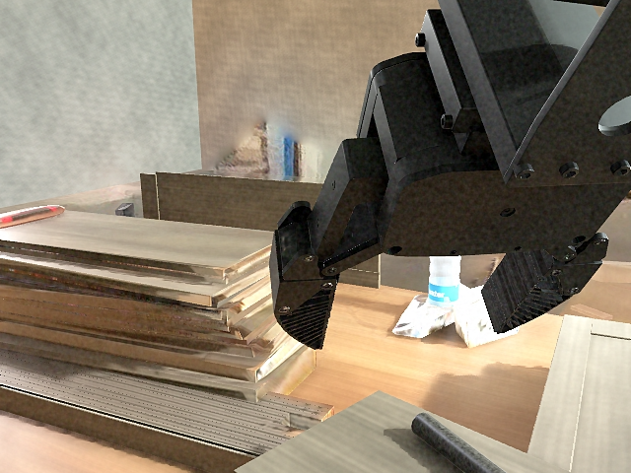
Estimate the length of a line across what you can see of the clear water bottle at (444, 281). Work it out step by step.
Real size ≈ 6.3 cm
Opposite edges: (428, 281), (459, 282)
Apparent size = sqrt((459 - 428)^2 + (282 - 281)^2) = 31 px
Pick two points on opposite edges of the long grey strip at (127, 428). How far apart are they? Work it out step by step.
Real size ≈ 4.3 cm
Opposite edges: (123, 446), (131, 418)
Apparent size = sqrt((131 - 123)^2 + (446 - 418)^2) = 29 px
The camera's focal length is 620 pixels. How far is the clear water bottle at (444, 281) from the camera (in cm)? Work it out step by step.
Depth = focal length * real size / apparent size = 620 * 6.3 / 31 = 126.0 cm
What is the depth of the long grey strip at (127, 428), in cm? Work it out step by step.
Depth = focal length * real size / apparent size = 620 * 4.3 / 29 = 91.9 cm
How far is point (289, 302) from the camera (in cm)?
26.8
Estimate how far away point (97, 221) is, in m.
1.241
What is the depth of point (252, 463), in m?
0.618
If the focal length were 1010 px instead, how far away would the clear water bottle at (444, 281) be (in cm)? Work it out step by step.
Depth = focal length * real size / apparent size = 1010 * 6.3 / 31 = 205.3 cm
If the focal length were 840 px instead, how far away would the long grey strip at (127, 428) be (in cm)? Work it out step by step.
Depth = focal length * real size / apparent size = 840 * 4.3 / 29 = 124.6 cm
